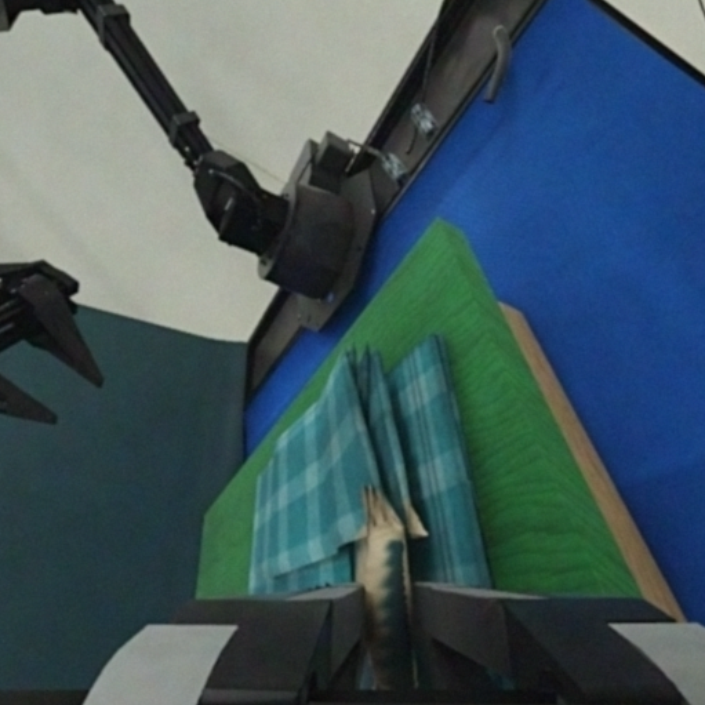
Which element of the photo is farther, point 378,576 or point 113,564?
point 113,564

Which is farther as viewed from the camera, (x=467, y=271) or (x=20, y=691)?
(x=467, y=271)

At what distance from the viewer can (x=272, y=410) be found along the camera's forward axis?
2.170ft

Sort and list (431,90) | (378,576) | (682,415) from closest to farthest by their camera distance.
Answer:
(378,576) < (682,415) < (431,90)

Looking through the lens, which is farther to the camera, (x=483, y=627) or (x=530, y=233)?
(x=530, y=233)

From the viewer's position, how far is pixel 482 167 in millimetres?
340

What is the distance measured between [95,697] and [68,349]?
0.362m

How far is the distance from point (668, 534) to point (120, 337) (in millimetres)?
818

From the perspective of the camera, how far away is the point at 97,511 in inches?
22.68

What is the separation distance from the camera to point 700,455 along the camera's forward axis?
16.0 cm

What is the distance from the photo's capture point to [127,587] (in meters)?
0.543

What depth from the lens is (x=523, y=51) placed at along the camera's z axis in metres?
0.316

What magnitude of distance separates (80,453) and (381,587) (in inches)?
25.88

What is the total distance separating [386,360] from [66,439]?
60.5 centimetres

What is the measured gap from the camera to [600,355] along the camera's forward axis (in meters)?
0.209

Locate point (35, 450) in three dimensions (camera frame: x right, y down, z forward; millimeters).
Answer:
(-461, 144, 580)

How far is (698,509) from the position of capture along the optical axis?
155mm

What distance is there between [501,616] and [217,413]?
740 mm

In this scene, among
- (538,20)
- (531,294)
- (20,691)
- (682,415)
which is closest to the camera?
(20,691)

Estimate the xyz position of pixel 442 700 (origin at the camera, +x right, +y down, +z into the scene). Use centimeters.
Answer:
(1.2, 4.8, 5.1)

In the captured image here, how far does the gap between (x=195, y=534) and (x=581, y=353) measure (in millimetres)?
617

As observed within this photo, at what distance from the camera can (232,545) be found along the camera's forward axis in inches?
15.49

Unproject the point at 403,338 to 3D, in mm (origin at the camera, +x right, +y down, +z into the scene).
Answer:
(29, -7, 221)
